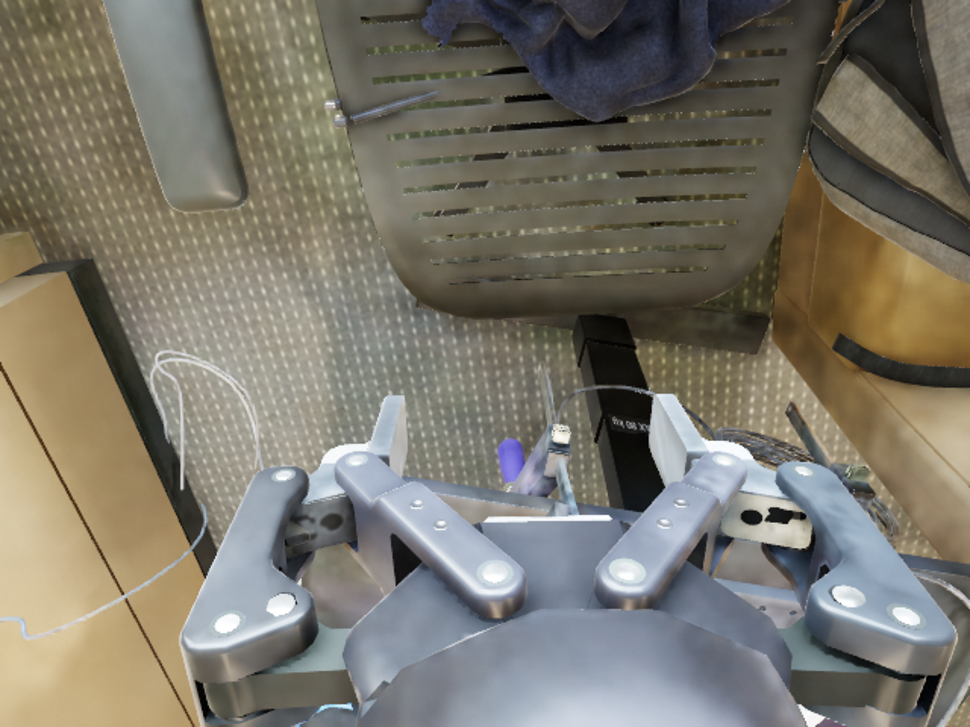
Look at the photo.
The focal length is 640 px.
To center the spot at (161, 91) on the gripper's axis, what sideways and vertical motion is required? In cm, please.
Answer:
Left 20.8 cm, up 9.6 cm.
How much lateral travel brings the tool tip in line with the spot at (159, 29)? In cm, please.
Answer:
Left 20.2 cm.
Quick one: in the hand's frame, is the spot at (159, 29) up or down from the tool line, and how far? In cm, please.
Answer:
Up 12.9 cm.
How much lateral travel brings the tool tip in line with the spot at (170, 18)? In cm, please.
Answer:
Left 19.5 cm.
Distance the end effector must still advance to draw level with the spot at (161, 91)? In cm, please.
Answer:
21.9 cm.
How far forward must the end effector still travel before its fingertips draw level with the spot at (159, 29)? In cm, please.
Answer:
21.9 cm.
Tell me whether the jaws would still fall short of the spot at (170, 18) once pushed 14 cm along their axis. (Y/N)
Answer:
Y.
